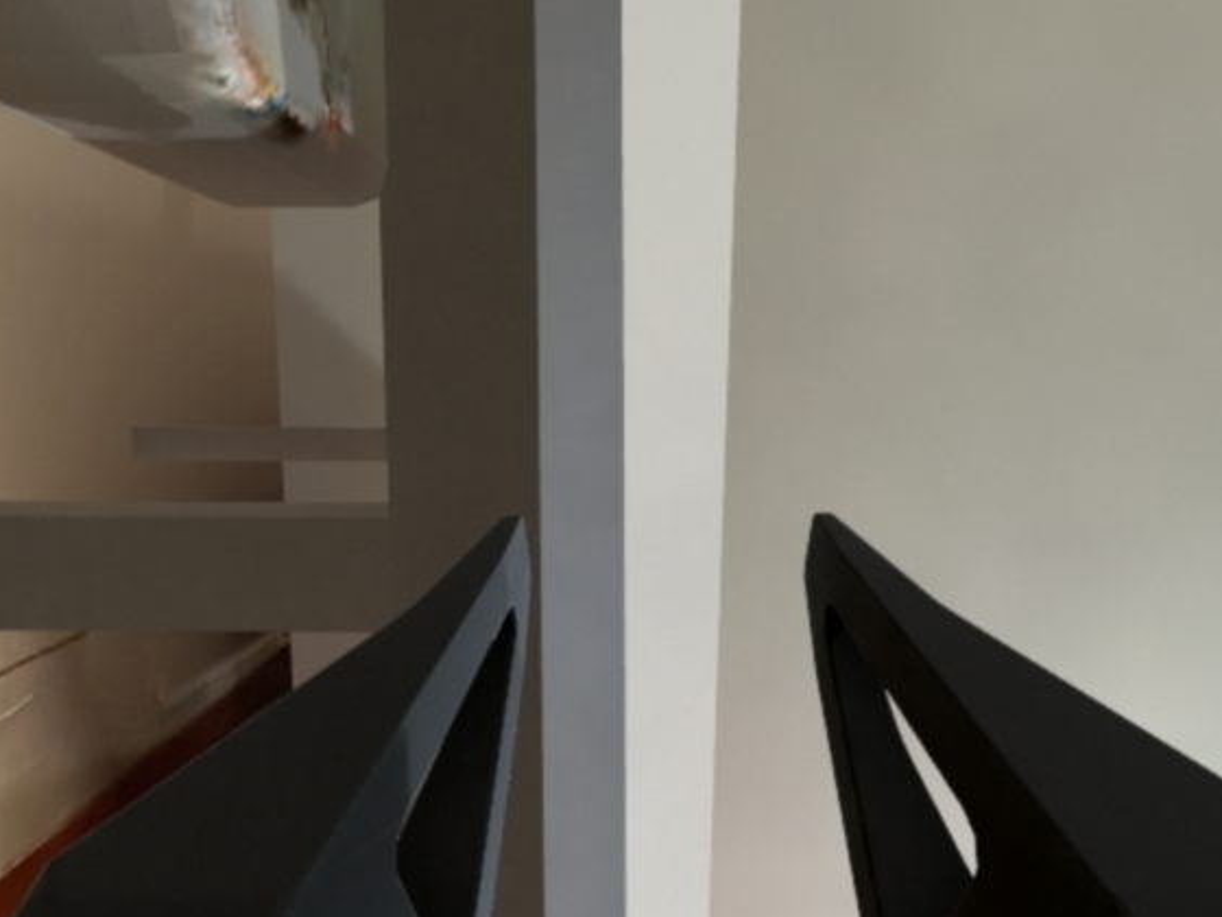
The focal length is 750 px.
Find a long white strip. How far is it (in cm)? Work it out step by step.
Location: (686, 448)
Edge pixels: (624, 413), (726, 413)
Size in the image = 726 - 624 = 102 px
Real size ≈ 1.6 cm
Depth = focal length * real size / size in the image = 750 * 1.6 / 102 = 11.8 cm
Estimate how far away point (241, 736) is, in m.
0.07
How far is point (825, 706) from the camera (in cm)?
11.3
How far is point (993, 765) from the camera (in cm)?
6.2
